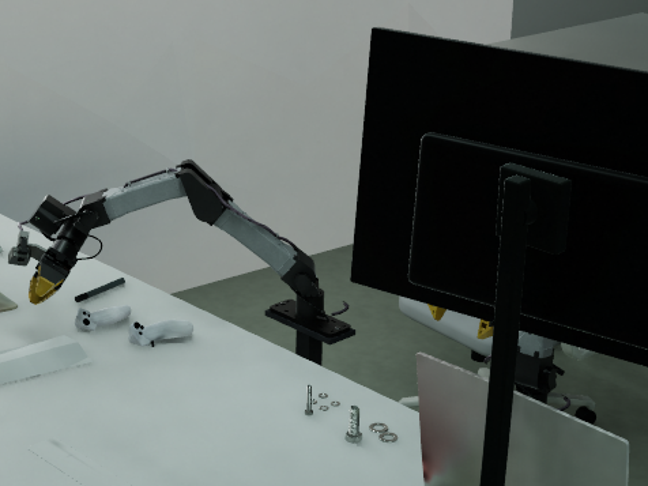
How much more depth does the white controller at (139, 338) have than the point at (464, 146)?
1. 1.2 meters
2. 2.0 meters
1. 1.2 meters
How much more depth does the point at (198, 425) have than the point at (583, 87)?
1. 1.9 meters
2. 3.8 meters
3. 0.9 meters
3. 0.9 meters
How much more depth does the point at (406, 475) have than the point at (425, 159)?
1. 0.3 meters
2. 0.6 meters
2. 0.6 meters
